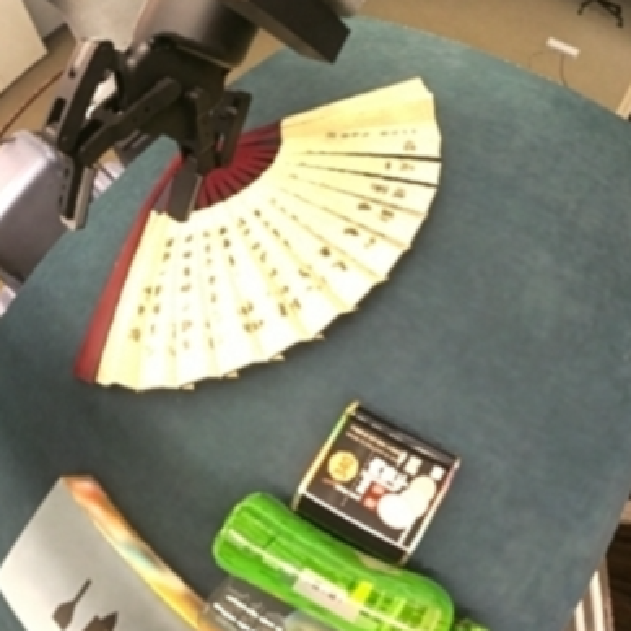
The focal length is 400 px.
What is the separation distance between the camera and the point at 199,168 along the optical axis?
267 mm

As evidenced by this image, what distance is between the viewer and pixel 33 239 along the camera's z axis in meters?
0.568

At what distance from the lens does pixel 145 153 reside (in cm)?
50.6

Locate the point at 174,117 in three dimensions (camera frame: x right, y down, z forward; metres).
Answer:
(-0.091, -0.118, 0.219)

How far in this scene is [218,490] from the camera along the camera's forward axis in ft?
1.049

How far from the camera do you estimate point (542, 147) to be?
432 mm

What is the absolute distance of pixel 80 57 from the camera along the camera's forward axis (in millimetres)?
151

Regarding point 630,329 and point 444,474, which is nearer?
point 444,474

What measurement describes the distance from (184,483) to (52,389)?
0.193 metres

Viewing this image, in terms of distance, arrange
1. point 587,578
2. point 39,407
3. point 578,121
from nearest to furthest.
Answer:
point 587,578
point 39,407
point 578,121

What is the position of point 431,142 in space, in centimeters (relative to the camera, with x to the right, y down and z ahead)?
(12.8, -19.9, 41.8)

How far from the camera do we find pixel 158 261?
39.7cm

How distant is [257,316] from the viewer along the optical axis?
1.173 feet

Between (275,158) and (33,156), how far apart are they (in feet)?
1.415

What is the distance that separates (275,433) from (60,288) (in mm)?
323

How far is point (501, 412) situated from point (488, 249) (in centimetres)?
16.7

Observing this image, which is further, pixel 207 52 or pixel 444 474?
pixel 444 474
